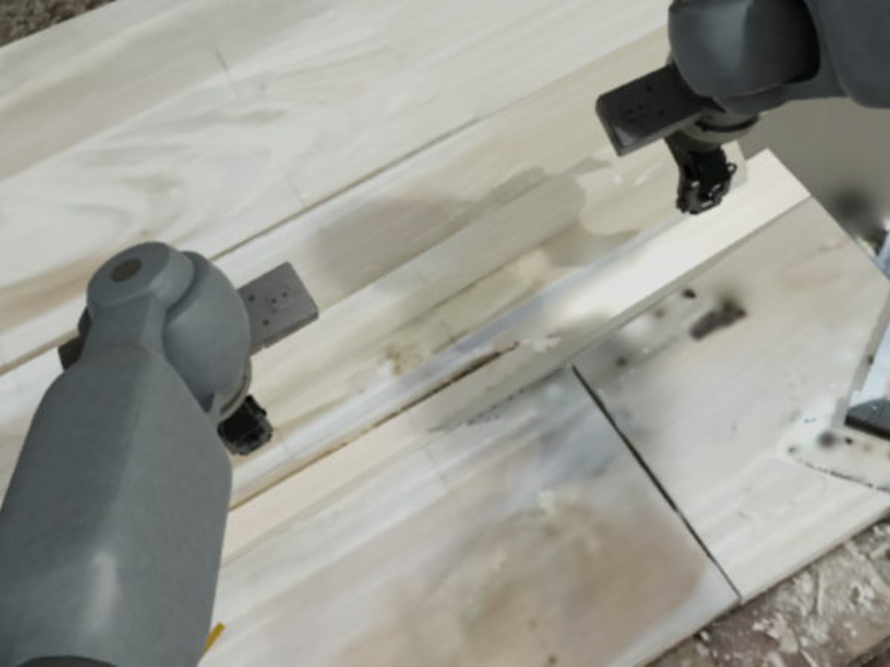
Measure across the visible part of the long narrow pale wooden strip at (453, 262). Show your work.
Real size ≈ 4.5 cm
Opposite edges: (441, 242), (467, 285)
Size in pixels = sqrt((467 - 441)^2 + (285 - 242)^2) = 50 px
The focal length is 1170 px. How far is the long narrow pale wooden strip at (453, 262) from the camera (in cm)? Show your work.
Depth = focal length * real size / size in pixels = 1170 * 4.5 / 50 = 105.3 cm
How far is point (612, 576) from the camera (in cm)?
91.2
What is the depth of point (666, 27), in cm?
119.4
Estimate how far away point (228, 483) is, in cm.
61.6
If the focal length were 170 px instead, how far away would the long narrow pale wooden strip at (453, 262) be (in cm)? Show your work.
Depth = focal length * real size / size in pixels = 170 * 4.5 / 50 = 15.3 cm
